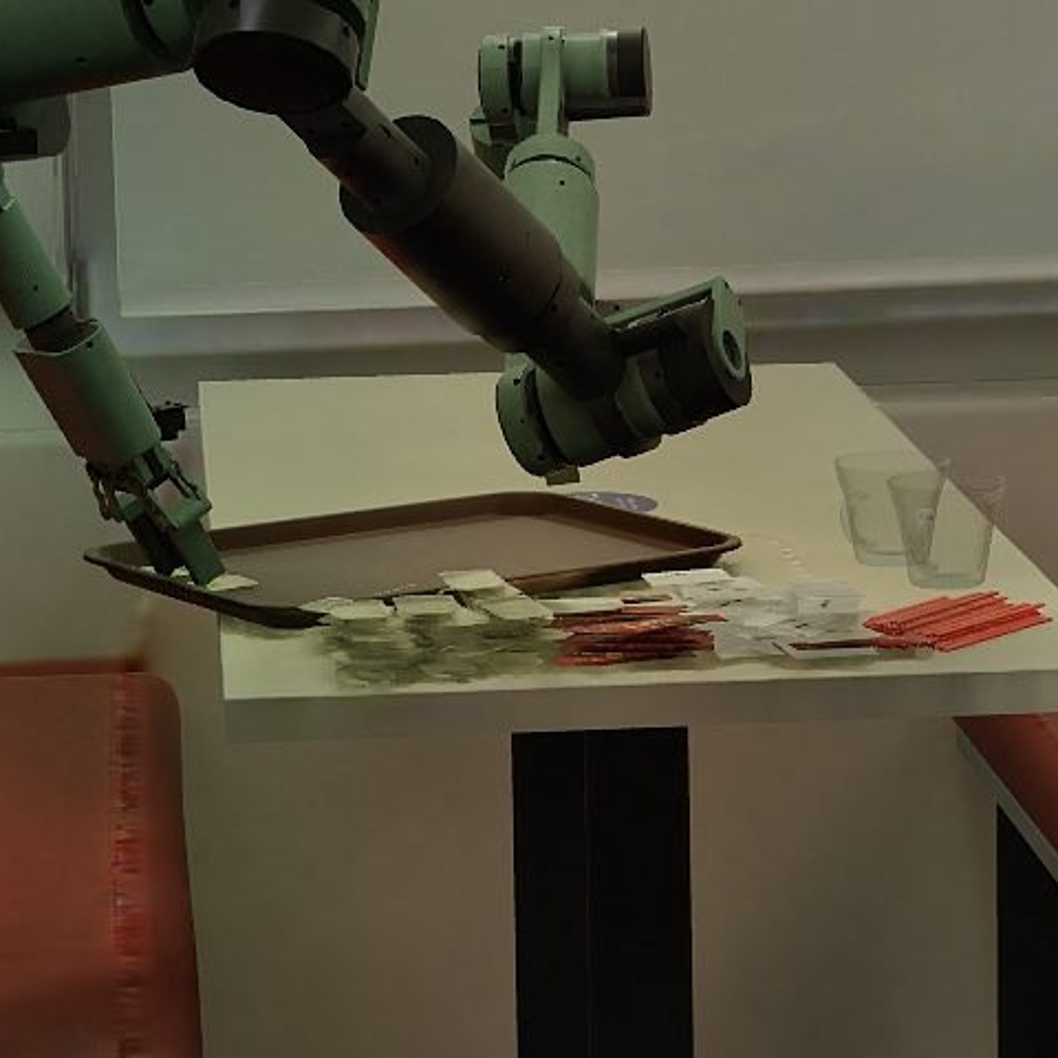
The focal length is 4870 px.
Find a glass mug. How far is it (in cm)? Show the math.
Pixel: (957, 536)
Edges: (899, 530), (993, 530)
Apparent size = 993 − 899 = 94 px
Actual size ≈ 6.7 cm
Depth = focal length × actual size / apparent size = 4870 × 6.7 / 94 = 347.1 cm
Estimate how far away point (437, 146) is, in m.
2.609
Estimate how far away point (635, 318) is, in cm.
282.9
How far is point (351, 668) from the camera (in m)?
3.230
